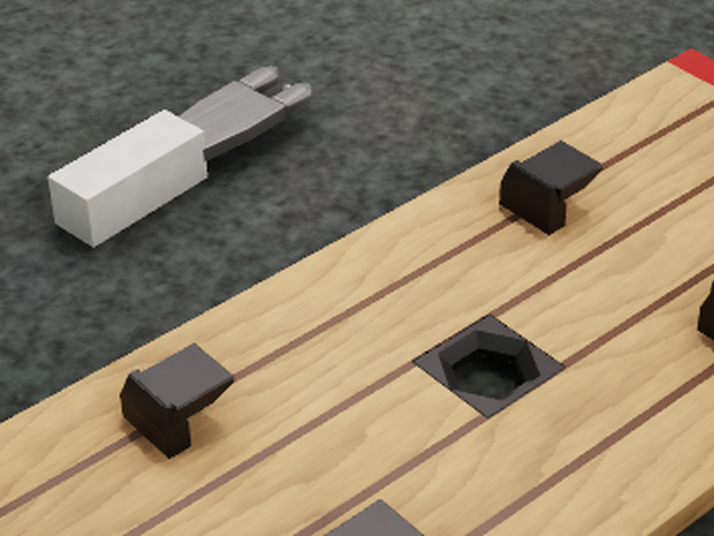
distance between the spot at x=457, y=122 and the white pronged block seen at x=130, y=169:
0.062 metres
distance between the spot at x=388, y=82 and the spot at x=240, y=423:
0.098 metres
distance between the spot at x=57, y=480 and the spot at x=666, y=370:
0.087 metres
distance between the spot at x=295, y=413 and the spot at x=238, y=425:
0.008 metres
